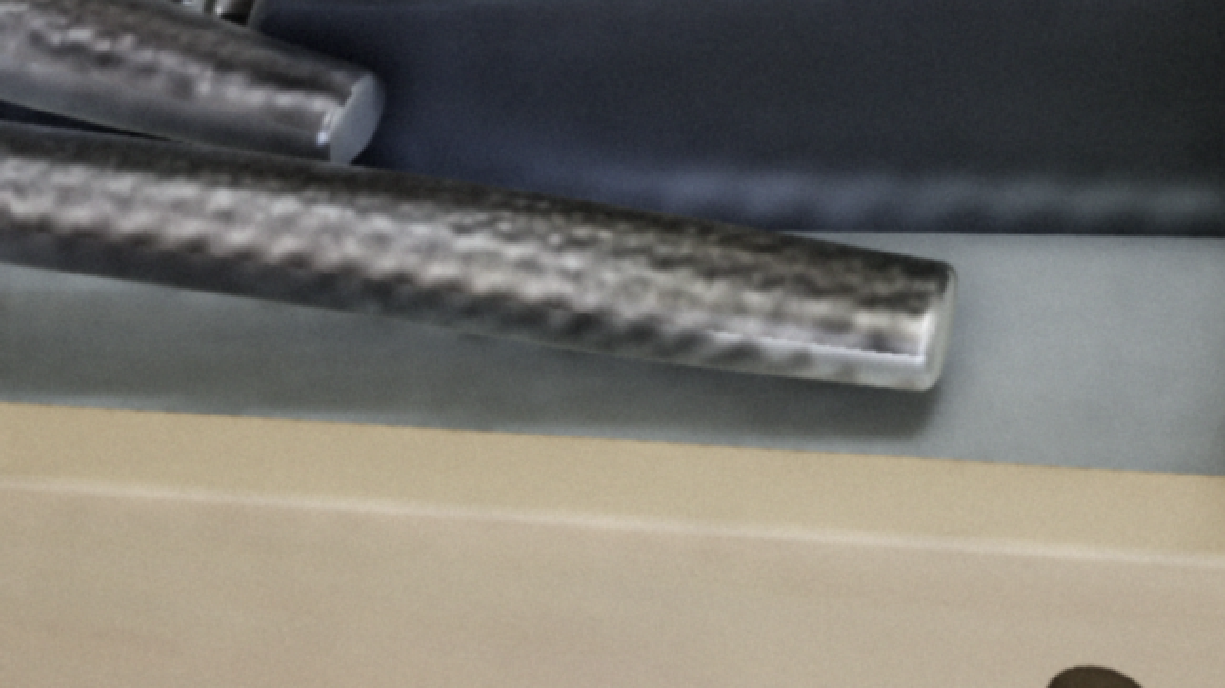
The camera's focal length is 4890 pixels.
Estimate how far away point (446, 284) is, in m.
0.582
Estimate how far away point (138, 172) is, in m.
0.594
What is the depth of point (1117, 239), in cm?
60.2
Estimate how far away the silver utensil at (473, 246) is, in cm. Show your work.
Real size ≈ 1.8 cm
Endpoints: (461, 331), (483, 185)
Size in pixels = √((483 - 461)² + (331 - 185)²) = 148 px
Distance = focal length · real size / size in pixels = 4890 · 1.8 / 148 = 59.5 cm
